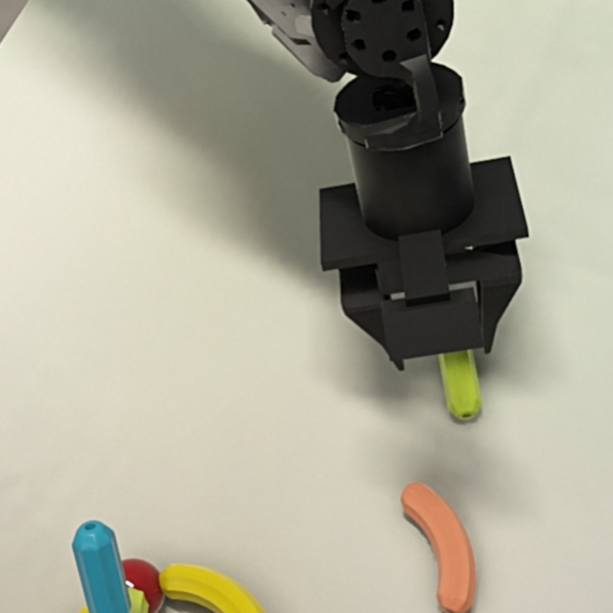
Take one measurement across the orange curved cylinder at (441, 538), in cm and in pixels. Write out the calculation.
Real size ≈ 7.2 cm
Endpoints: (420, 482), (468, 609)
Apparent size = √((468 − 420)² + (609 − 482)²) = 136 px
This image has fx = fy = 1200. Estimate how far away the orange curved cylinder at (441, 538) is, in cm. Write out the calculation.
Distance from the camera = focal length × real size / apparent size = 1200 × 7.2 / 136 = 63.5 cm
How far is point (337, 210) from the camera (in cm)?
62.0
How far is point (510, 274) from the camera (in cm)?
59.6
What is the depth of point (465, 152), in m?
0.577
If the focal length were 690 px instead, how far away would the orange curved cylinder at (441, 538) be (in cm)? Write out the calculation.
Distance from the camera = focal length × real size / apparent size = 690 × 7.2 / 136 = 36.5 cm
